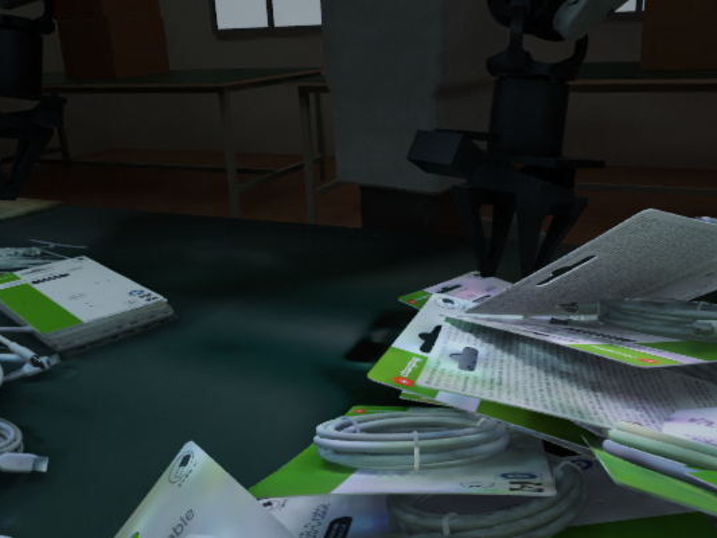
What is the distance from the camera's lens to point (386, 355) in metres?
0.295

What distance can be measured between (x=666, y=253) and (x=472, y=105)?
60.5 cm

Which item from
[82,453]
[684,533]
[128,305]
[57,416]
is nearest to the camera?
[684,533]

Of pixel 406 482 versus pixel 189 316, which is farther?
pixel 189 316

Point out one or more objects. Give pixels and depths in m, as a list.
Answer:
- white coil (7, 432): 0.441 m

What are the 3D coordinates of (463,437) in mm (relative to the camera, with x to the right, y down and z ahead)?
(38, 61, 256)

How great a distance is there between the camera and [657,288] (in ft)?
1.162

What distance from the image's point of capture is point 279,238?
856 mm

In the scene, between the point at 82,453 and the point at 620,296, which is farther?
the point at 82,453

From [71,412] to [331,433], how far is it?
0.285 metres

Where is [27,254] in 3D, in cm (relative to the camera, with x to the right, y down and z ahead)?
(-37.3, -1.6, 82.1)

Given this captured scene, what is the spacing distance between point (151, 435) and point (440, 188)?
19.84 inches

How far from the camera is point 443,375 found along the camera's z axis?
236 mm

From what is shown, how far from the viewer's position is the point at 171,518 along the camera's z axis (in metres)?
0.242

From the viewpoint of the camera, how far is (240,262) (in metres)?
0.773

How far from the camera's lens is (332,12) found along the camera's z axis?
0.874m

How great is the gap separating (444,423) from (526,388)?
0.243 feet

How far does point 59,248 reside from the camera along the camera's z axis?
863 millimetres
